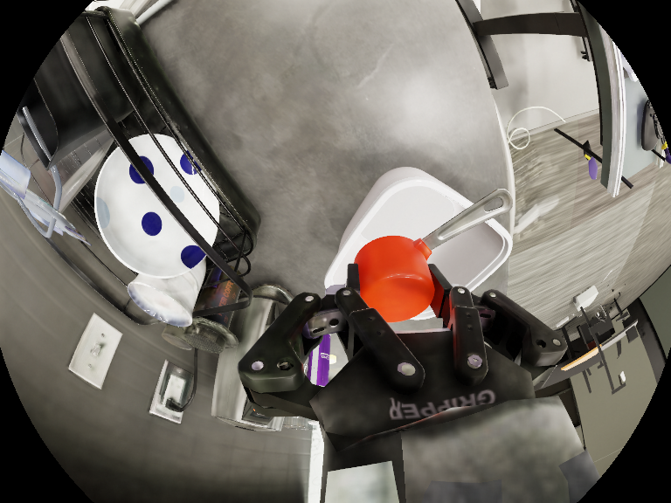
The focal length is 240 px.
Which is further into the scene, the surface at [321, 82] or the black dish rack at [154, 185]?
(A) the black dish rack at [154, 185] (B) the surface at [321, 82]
B
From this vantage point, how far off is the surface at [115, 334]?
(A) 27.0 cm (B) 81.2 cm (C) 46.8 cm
A
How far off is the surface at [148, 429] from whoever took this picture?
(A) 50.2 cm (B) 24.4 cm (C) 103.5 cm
B
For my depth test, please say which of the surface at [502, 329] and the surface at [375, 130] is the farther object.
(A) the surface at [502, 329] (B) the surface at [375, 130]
B
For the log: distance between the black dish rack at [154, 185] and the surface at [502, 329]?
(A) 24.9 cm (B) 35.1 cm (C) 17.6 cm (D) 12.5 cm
A
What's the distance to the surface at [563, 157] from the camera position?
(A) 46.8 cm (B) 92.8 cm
B
